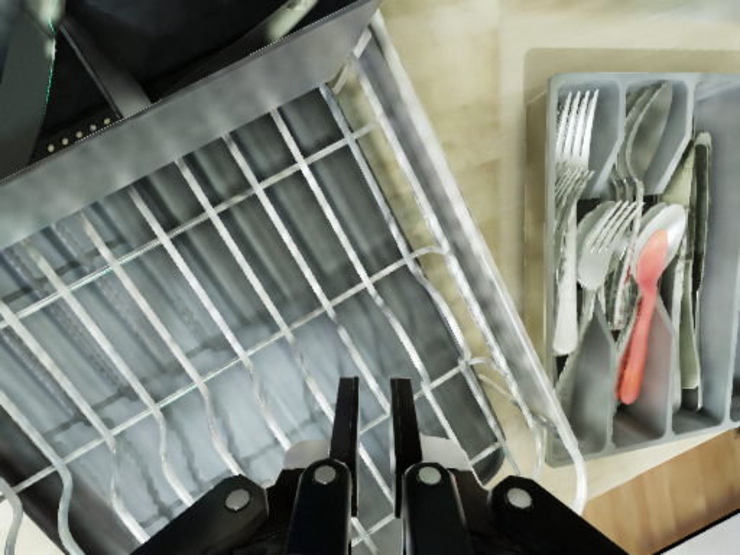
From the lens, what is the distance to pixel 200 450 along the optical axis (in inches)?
11.23

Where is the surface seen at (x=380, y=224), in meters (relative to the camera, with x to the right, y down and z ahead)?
(0.008, -0.038, 0.290)

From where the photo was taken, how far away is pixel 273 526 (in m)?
0.086

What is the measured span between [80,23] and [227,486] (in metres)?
0.175

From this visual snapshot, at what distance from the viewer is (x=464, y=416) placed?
0.333 metres

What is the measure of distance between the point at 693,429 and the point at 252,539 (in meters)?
0.425

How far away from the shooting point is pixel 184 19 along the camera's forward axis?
0.601 ft

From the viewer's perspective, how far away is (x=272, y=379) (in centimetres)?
28.9

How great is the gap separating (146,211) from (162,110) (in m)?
0.108

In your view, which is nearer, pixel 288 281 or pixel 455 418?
pixel 288 281

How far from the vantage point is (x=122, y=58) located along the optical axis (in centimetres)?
18.5

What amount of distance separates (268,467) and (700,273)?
0.405m

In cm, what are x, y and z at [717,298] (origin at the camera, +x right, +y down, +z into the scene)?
(31.2, 1.9, 35.9)

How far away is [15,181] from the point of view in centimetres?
12.6

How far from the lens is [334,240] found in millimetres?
283

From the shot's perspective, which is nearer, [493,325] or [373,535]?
[493,325]

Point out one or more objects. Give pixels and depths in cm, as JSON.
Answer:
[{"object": "knife", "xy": [703, 179], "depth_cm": 34.9}, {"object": "red-orange spoon", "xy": [656, 257], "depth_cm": 34.7}, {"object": "fork", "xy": [591, 260], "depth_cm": 32.9}]
